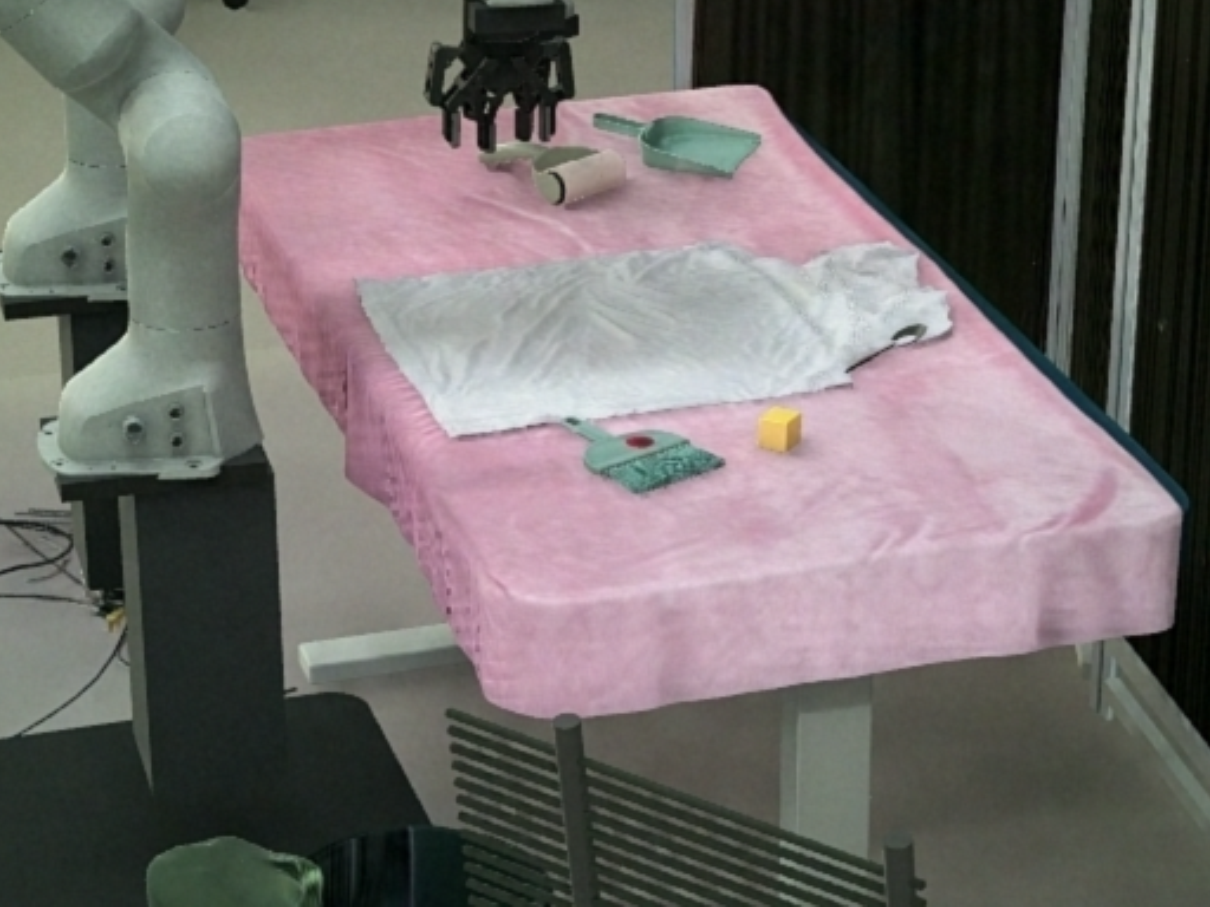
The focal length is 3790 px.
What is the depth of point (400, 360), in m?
4.025
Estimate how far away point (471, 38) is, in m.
3.712
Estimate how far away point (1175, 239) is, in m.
4.390
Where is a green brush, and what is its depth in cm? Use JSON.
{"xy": [643, 449], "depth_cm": 378.7}
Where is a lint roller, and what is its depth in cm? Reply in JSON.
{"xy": [570, 185], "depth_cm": 445.7}
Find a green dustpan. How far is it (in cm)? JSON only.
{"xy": [658, 145], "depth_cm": 466.6}
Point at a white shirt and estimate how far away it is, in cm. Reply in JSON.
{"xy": [599, 329], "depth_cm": 411.1}
